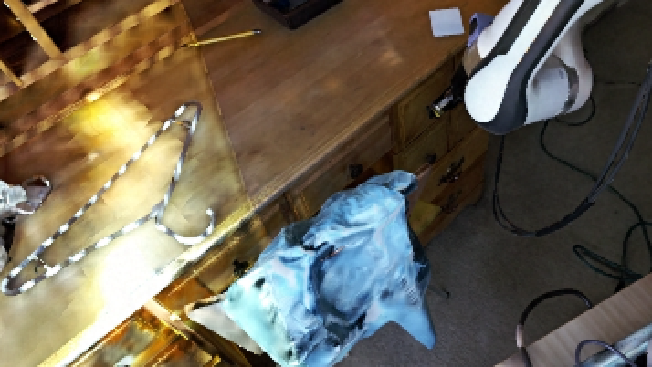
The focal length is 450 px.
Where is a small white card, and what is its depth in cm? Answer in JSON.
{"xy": [448, 26], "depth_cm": 89.8}
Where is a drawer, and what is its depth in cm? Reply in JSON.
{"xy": [178, 364], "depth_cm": 82.3}
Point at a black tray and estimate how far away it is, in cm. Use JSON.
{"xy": [307, 11], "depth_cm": 94.6}
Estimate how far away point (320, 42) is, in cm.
92.3
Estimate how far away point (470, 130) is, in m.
1.176
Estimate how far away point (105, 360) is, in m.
0.677
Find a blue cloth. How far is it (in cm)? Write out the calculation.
Pixel: (371, 285)
Opposite edges: (232, 318), (425, 254)
Apparent size = sqrt((425 - 232)**2 + (318 - 254)**2) = 203 px
Actual size ~ 28.6 cm
Distance from the camera = focal length * actual size / apparent size = 450 * 28.6 / 203 = 63.4 cm
